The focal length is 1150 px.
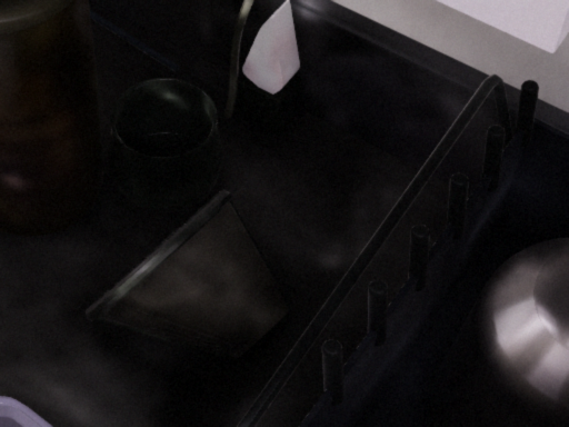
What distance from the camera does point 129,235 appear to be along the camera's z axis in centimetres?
77.9

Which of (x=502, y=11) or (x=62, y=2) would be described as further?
(x=62, y=2)

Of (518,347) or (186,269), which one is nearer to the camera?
(518,347)

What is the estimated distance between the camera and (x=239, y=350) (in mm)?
721

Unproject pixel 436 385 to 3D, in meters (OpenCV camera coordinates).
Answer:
(0.089, 0.101, 0.676)

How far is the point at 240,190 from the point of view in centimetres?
80.7

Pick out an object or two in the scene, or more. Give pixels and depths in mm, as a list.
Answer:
- black dish rack [528,210]: 742 mm
- dark round container [152,117]: 818 mm

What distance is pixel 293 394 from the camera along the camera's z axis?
71.4 cm

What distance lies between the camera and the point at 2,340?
0.726m

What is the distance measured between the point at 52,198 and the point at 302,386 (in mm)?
201

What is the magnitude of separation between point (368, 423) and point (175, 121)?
0.885 feet

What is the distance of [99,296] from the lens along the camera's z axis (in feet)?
2.457

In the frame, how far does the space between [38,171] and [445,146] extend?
253 mm

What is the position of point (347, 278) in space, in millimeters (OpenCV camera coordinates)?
(32, 33, 591)

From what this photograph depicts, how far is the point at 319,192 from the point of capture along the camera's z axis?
0.809 meters

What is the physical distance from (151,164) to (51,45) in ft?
0.437

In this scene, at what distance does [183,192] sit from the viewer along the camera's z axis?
771mm

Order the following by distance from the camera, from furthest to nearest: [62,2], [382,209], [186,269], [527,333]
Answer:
[382,209] > [186,269] > [62,2] > [527,333]
